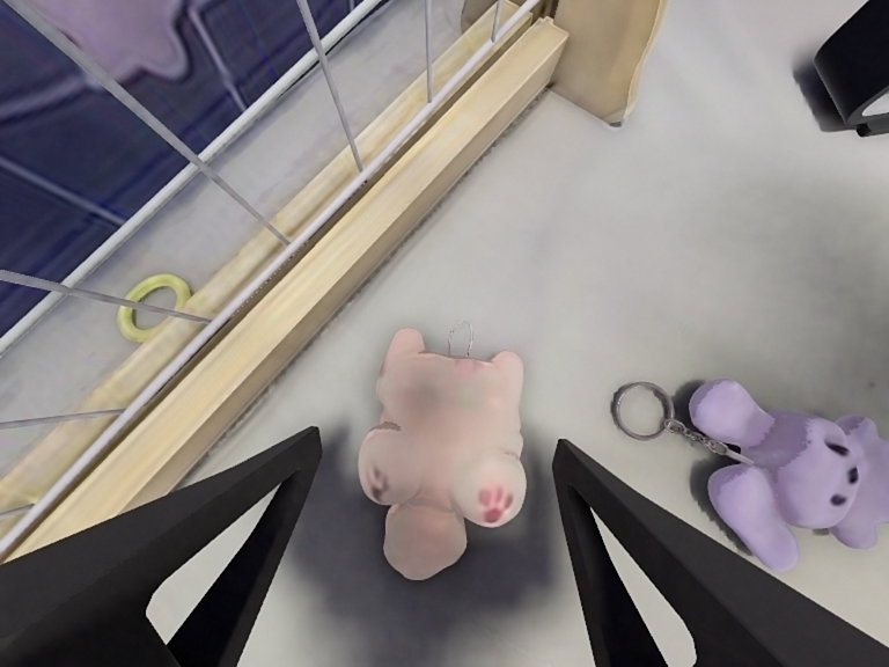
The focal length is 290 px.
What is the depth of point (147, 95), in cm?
15.3
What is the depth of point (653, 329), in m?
0.163
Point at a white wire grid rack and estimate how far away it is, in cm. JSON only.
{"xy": [349, 226], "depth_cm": 14.5}
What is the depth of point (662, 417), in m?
0.153
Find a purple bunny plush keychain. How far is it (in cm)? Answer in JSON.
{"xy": [834, 493], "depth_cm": 11.8}
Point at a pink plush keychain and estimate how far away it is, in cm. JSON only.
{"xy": [463, 444], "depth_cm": 12.1}
